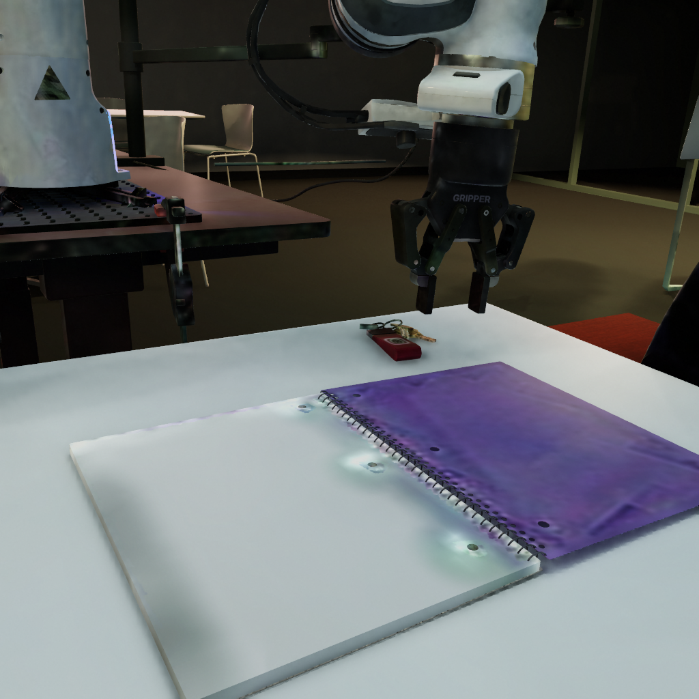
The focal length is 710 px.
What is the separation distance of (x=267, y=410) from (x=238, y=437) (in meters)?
0.050

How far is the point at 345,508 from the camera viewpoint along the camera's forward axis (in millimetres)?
439

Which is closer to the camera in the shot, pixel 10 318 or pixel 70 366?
pixel 70 366

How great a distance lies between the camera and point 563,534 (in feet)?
1.371

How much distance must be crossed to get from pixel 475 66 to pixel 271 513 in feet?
1.278

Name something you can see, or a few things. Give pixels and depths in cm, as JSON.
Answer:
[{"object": "keys", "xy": [387, 340], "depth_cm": 73.9}, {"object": "spiral notebook", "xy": [316, 526], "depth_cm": 41.9}]

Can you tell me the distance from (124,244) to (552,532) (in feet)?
1.742

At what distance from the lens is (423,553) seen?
1.307 ft

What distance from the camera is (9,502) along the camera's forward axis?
450mm

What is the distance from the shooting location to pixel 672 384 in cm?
67.5

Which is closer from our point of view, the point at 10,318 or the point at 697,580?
the point at 697,580

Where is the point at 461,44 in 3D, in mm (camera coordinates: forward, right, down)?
(579, 91, -249)

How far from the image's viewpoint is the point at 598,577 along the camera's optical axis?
398mm

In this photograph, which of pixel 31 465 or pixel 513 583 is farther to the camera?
pixel 31 465

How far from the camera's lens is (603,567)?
406 millimetres

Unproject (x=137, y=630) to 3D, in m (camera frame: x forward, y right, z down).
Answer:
(0.348, -0.104, 0.137)

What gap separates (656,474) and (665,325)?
0.270 metres

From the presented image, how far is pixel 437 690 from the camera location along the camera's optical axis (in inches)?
12.54
